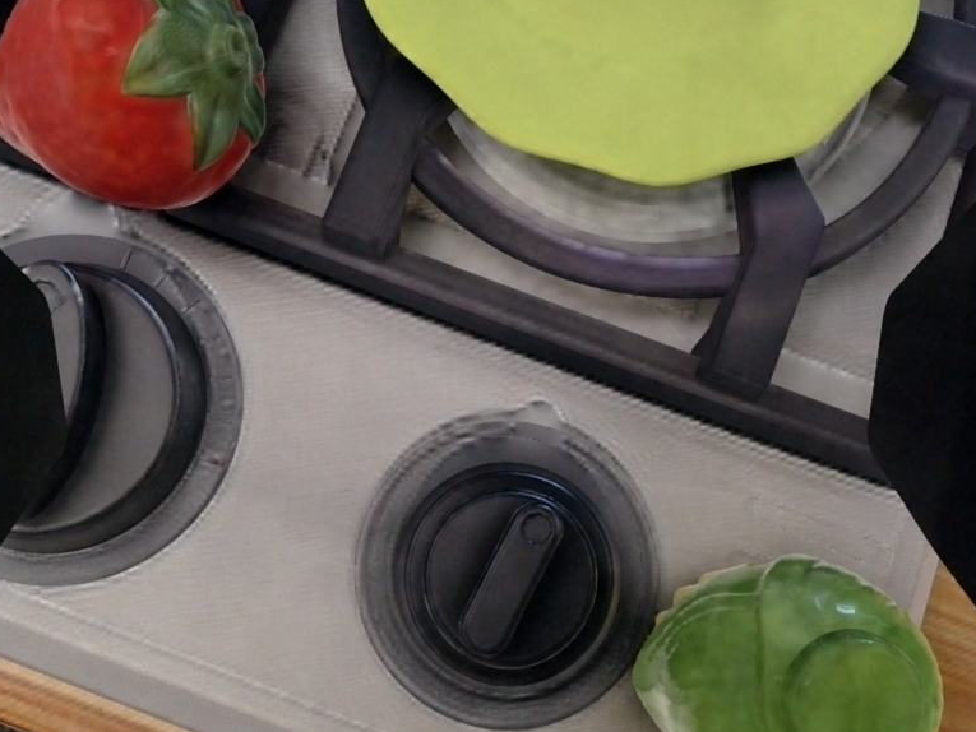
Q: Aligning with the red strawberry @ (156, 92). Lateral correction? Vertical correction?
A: Left 43 mm and up 2 mm
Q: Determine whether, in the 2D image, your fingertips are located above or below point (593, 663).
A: Above
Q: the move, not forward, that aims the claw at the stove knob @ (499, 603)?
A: Right 4 mm and down 69 mm
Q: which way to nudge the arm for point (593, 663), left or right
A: Right
